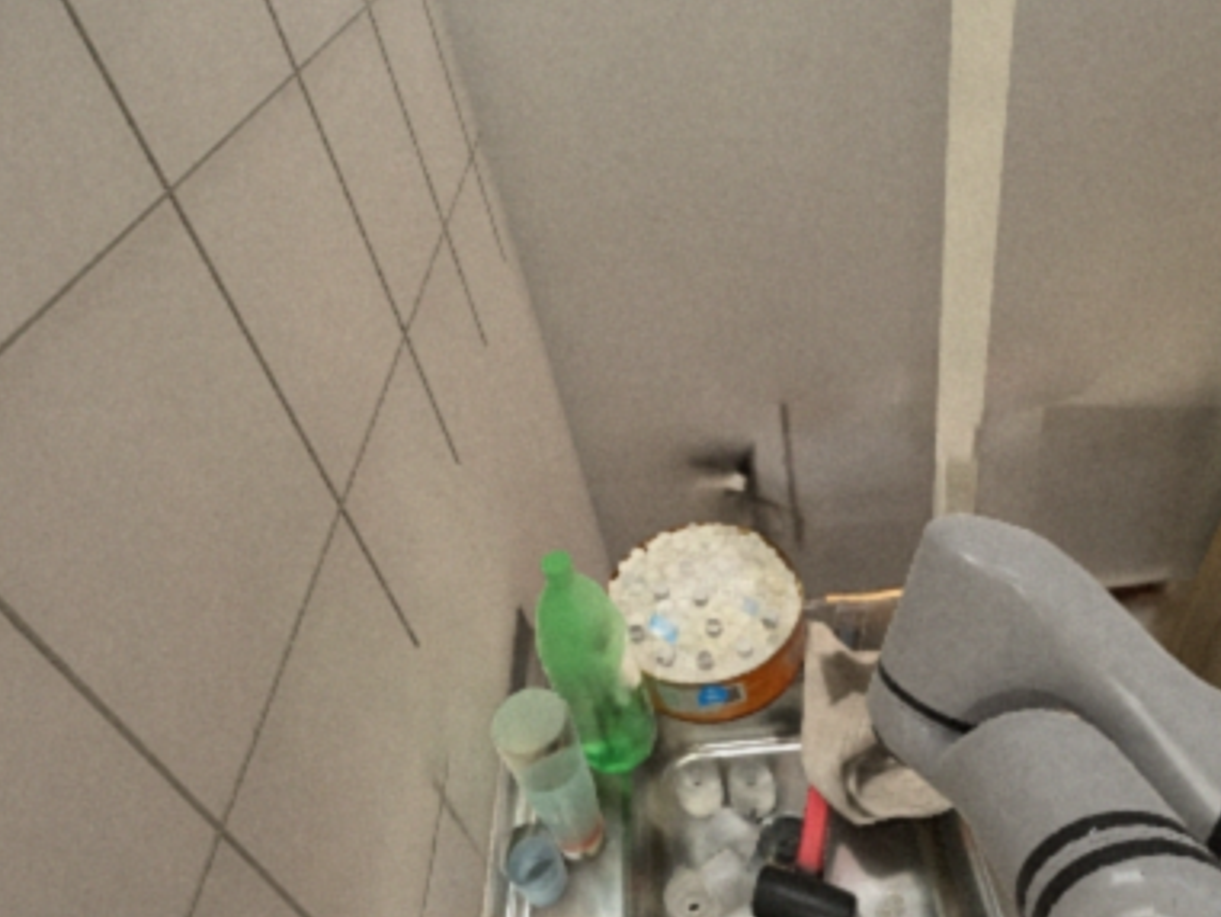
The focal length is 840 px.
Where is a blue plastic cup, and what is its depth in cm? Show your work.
Pixel: (527, 854)
Endpoints: (508, 833), (565, 891)
Size in pixels = sqrt((565 - 508)^2 + (891 - 833)^2) = 81 px
True size ≈ 8.0 cm
Distance from the camera = focal length * true size / size in pixels = 840 * 8.0 / 81 = 83.0 cm
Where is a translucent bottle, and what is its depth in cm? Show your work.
Pixel: (543, 751)
Endpoints: (524, 791), (585, 760)
Size in pixels = sqrt((585 - 524)^2 + (791 - 760)^2) = 68 px
True size ≈ 6.2 cm
Distance from the camera = focal length * true size / size in pixels = 840 * 6.2 / 68 = 76.6 cm
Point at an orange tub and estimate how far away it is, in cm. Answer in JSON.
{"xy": [725, 697], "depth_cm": 90.6}
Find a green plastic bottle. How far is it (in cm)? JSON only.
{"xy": [588, 623], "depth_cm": 78.8}
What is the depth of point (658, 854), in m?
0.957
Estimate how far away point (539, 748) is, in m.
0.723
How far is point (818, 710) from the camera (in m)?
0.909
